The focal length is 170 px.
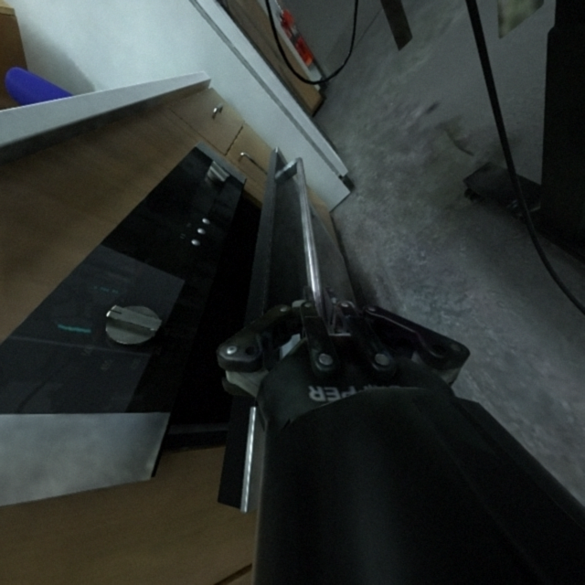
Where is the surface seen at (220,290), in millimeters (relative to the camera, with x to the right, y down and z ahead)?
(-365, -12, 872)

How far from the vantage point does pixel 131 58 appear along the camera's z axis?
0.679 meters

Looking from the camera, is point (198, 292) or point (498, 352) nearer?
point (198, 292)

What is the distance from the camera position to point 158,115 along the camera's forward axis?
0.394 meters

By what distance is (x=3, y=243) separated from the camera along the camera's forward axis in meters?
0.161

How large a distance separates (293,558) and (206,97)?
0.994m

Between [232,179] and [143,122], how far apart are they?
7.37 inches

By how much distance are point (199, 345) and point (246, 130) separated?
933 mm

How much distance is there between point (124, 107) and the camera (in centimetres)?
31.3

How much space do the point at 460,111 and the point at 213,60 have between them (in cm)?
105.9

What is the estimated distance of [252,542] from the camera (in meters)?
0.181

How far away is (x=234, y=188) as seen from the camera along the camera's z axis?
41.9cm

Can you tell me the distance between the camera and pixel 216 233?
31.1cm

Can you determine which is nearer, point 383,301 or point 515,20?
point 515,20

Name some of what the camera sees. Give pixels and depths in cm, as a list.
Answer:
- oven knob [120,328]: 15.6 cm
- white panel [233,33]: 64.4 cm

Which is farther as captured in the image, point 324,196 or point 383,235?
point 324,196

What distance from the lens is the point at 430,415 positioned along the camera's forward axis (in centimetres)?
3.6

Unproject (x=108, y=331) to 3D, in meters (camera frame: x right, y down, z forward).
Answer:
(-0.162, 0.034, 0.151)
